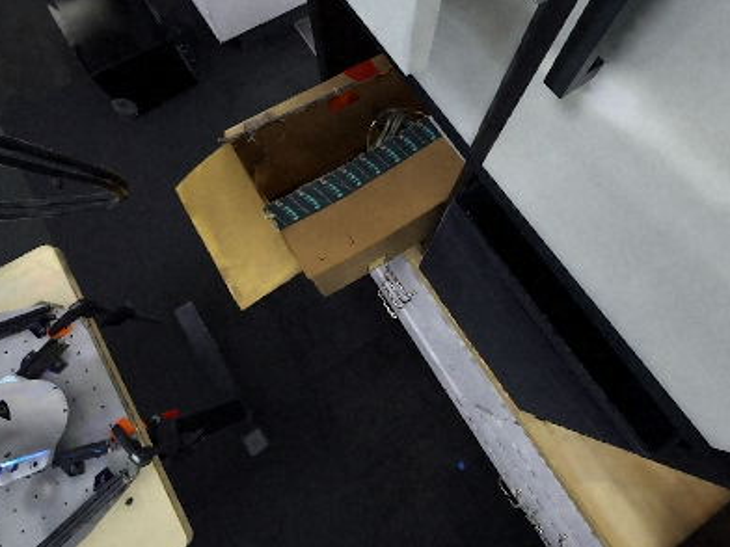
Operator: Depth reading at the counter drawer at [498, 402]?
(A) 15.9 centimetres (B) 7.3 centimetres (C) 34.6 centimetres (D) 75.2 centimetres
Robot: (D)
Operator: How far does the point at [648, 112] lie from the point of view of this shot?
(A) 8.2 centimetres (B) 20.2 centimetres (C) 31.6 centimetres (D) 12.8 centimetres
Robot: (B)
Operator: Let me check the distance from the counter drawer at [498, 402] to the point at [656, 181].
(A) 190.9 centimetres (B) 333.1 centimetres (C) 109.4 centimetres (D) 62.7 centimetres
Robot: (D)
